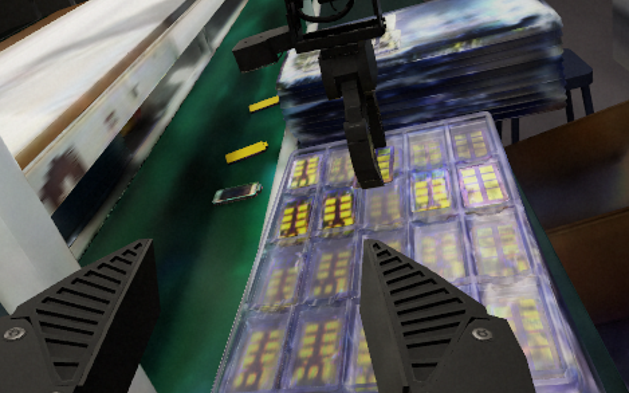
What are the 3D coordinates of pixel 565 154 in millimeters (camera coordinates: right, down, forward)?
(581, -96, 1324)

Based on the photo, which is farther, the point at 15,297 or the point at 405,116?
the point at 405,116

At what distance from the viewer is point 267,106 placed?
1.521 meters

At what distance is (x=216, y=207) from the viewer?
1120mm

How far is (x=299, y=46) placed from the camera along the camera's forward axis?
2.037 feet

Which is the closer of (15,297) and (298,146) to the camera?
(15,297)

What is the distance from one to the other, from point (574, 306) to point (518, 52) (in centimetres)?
56.3

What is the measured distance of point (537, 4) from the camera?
114.9 centimetres

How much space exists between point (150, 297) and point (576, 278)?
101.5cm

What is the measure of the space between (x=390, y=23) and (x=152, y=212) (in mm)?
694

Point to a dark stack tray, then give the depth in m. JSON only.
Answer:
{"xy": [519, 77], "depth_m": 1.068}

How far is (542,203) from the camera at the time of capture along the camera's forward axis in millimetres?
1372

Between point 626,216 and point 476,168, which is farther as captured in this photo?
point 626,216

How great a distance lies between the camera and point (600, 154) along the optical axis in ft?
4.425

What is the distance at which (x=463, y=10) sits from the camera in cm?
126.3

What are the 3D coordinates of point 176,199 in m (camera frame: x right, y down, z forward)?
(-0.303, 0.006, 1.205)

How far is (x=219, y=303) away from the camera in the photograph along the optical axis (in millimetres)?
847

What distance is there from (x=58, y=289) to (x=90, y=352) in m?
0.030
